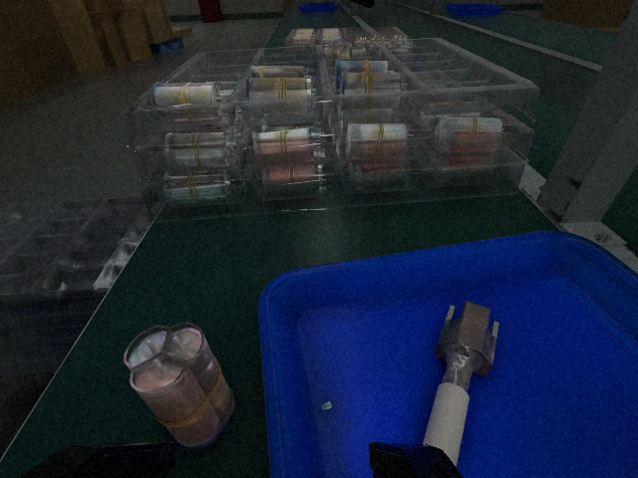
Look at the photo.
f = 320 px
Operator: Can you tell me whether the spot at (582, 246) or the spot at (360, 443) is closer to the camera?
1) the spot at (582, 246) 2) the spot at (360, 443)
Robot: 2
Operator: Can you estimate how far the filled clear tray seen at (472, 150) is from the spot at (582, 246)?
1) 132 mm 2) 211 mm
Robot: 1
Operator: Out of the spot at (96, 287) and the filled clear tray seen at (472, 150), which is closer in?
1) the spot at (96, 287) 2) the filled clear tray seen at (472, 150)
Robot: 2
Operator: Check which of the spot at (248, 433) and the spot at (205, 185) is farther from the camera.
1) the spot at (205, 185) 2) the spot at (248, 433)
Robot: 1
Operator: How far away from the viewer does the spot at (533, 374) sit?
1) 188 mm 2) 97 mm
Robot: 1
